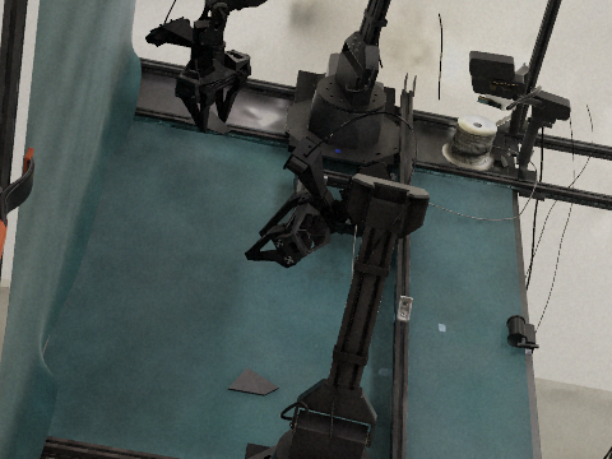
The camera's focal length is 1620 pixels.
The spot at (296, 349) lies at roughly 239 cm from the camera.
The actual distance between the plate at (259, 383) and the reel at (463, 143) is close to 77 cm.
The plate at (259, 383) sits 231 cm from the camera.
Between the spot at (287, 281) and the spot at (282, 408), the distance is 30 cm.
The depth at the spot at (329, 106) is 279 cm.
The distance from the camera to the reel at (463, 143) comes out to 289 cm.
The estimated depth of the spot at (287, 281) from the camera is 252 cm.
